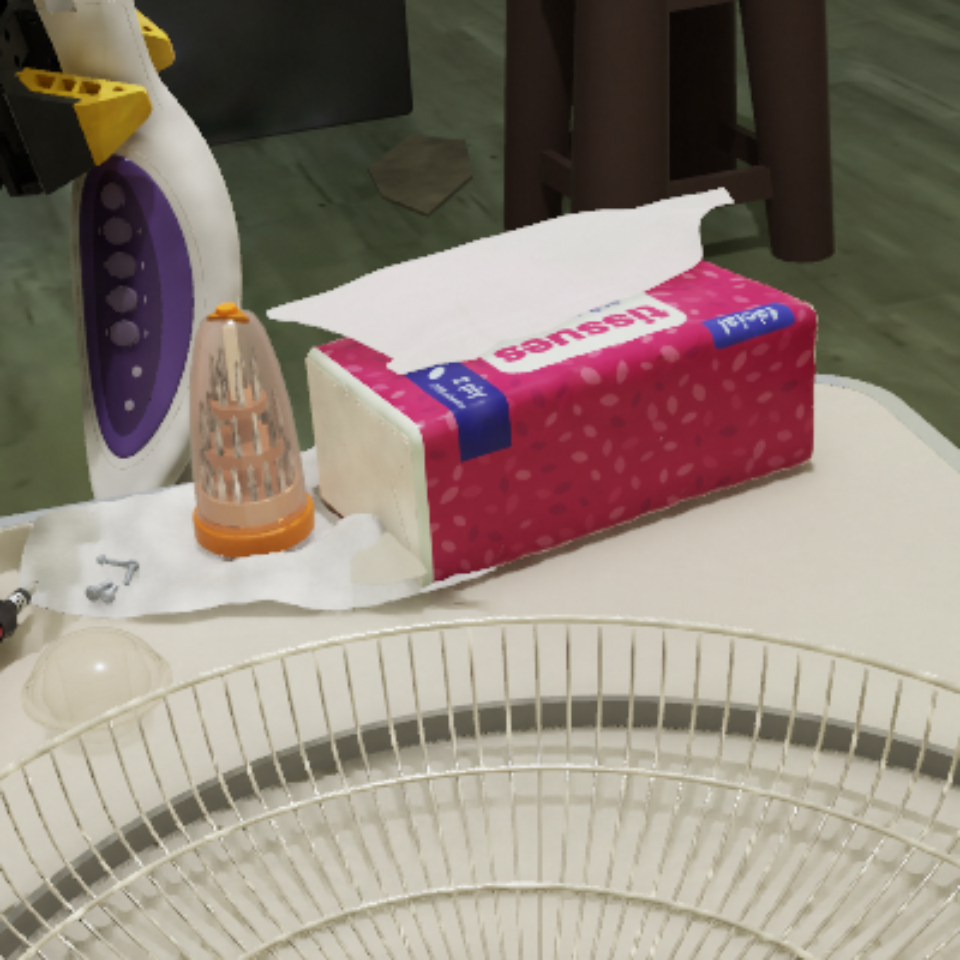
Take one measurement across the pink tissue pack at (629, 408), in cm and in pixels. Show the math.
Physical size ≈ 22.1 cm
Edges: (319, 476), (815, 369)
Apparent size = sqrt((815 - 319)^2 + (476 - 369)^2) = 507 px
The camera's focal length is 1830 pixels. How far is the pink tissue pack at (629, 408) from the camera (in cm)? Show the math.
Distance from the camera = focal length * physical size / apparent size = 1830 * 22.1 / 507 = 79.8 cm
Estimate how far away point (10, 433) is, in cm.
219.7
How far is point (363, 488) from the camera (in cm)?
79.2
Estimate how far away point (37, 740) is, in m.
0.711
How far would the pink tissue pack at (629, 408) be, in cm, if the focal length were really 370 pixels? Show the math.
Distance from the camera = focal length * physical size / apparent size = 370 * 22.1 / 507 = 16.1 cm
